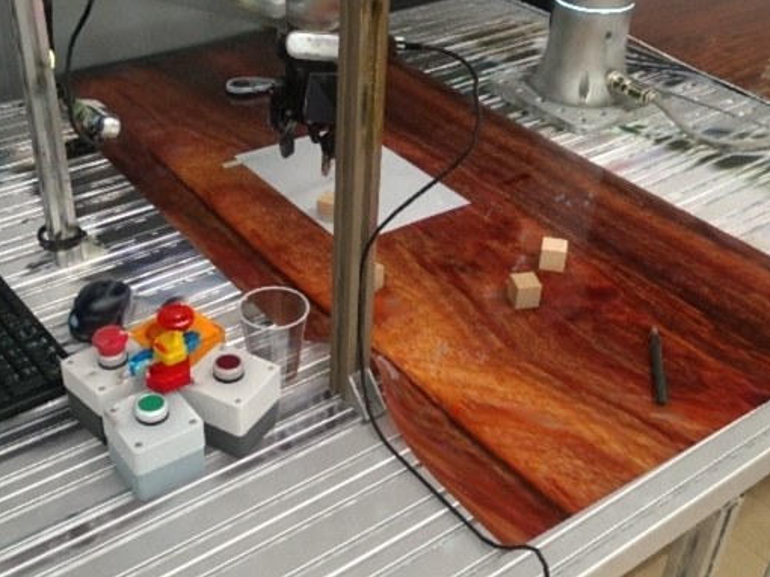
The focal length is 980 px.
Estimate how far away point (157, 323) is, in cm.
101.4
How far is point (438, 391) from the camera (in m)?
1.03
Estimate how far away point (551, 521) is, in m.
0.89
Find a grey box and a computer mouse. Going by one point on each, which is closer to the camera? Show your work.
Grey box: at (139, 446), depth ~ 87.1 cm
Computer mouse: at (91, 307), depth ~ 109.0 cm
Compare the depths: 87.1 < 109.0
Answer: grey box
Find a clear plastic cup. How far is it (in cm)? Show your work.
Pixel: (263, 310)
Edge pixels: (241, 328), (303, 339)
Size in the image = sqrt((303 - 241)**2 + (339 - 328)**2) = 63 px
Actual size ~ 6.5 cm
Depth = focal length * actual size / size in the image = 980 * 6.5 / 63 = 101.1 cm
